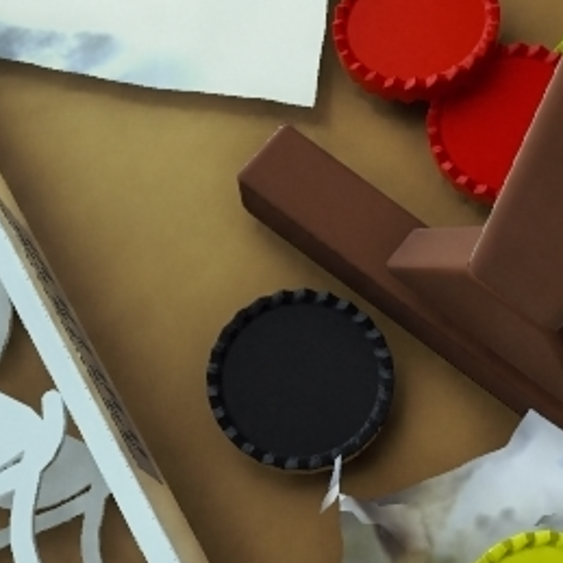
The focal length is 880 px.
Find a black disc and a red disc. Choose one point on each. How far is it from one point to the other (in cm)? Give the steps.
Black disc: pixel (322, 357), depth: about 15.2 cm
Red disc: pixel (405, 48), depth: about 16.5 cm
Gap across the image: about 6.0 cm
Depth gap = 16.5 - 15.2 = 1.3 cm
Total distance = sqrt(gap across the image^2 + depth gap^2) = sqrt(6.0^2 + 1.3^2) = 6.1 cm
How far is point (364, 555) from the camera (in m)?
0.12
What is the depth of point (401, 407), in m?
0.15
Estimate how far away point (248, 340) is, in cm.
15.1
